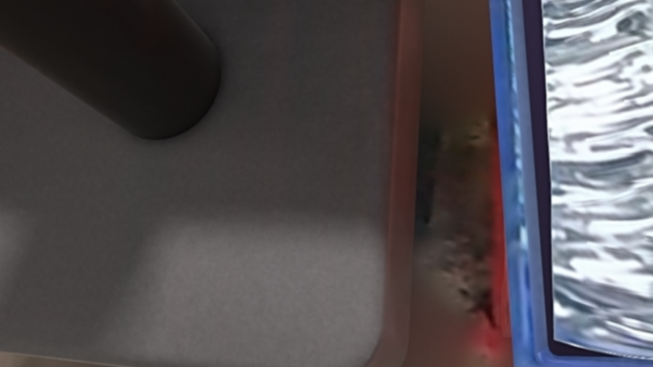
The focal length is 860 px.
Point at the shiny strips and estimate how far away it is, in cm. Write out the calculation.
Location: (628, 121)
Edge pixels: (610, 76), (610, 175)
Span in the image = 175 − 76 = 99 px
True span ≈ 6.1 cm
Depth = focal length × true span / span in the image = 860 × 6.1 / 99 = 53.0 cm
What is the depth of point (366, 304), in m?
0.764
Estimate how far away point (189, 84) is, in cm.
81.4
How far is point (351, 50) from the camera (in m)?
0.840
